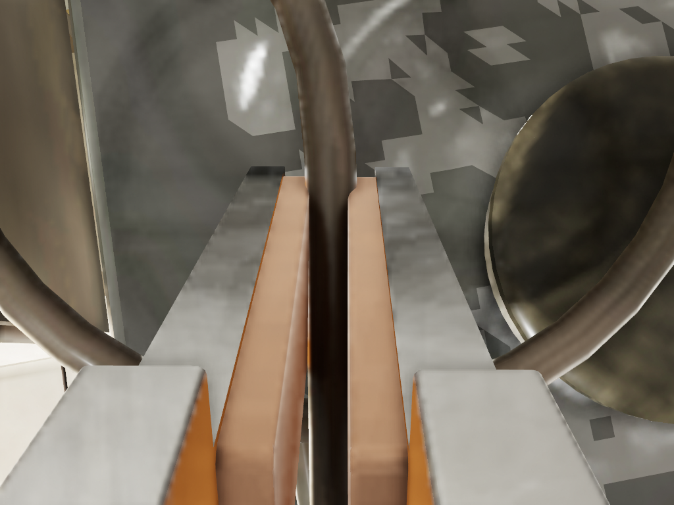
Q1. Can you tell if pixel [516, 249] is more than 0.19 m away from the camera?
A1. no

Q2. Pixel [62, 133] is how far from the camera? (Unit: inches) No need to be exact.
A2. around 32 in

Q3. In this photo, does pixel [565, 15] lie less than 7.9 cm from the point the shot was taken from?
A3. no

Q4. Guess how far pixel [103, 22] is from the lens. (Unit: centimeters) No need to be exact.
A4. around 17 cm

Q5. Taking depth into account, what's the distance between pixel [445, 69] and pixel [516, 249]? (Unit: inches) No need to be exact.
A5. around 2 in

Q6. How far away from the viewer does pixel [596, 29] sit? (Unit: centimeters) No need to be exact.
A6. around 18 cm

